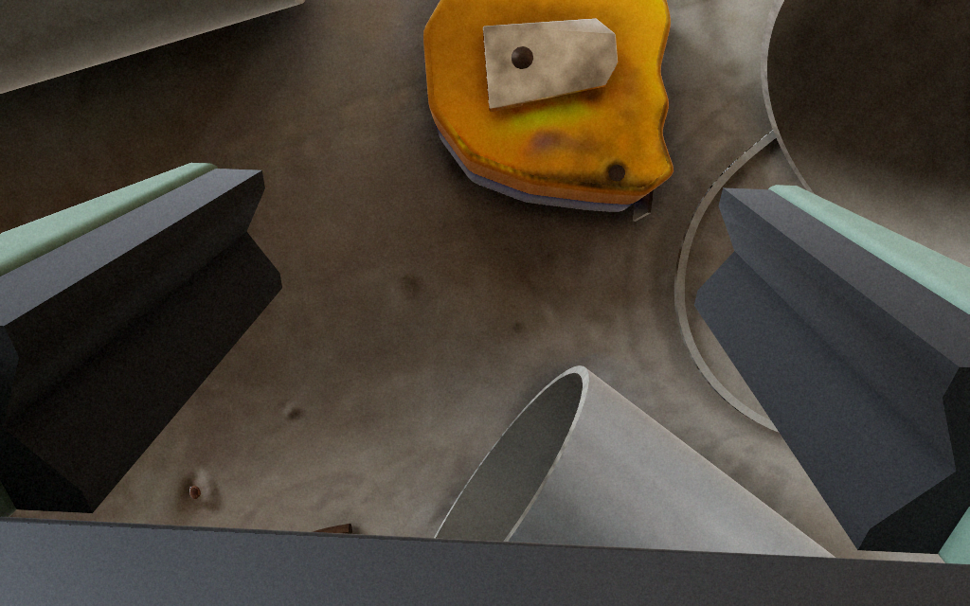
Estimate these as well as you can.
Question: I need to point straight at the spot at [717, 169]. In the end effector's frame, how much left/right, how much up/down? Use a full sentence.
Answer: The gripper should go 7.3 cm to the right and 1.0 cm down.

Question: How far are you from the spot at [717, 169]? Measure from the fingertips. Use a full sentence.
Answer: Measured at the fingertips, my distance to the spot at [717, 169] is 10.9 cm.

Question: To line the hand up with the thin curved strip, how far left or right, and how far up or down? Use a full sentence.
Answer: Centering the claw on the thin curved strip means moving it 6.4 cm to the right and 2.9 cm down.

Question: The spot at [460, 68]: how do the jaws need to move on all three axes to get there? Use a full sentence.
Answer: Along the gripper's own axes, the spot at [460, 68] is offset from the fingertips by 1.0 cm to the left, 2.2 cm up and 6.1 cm forward.

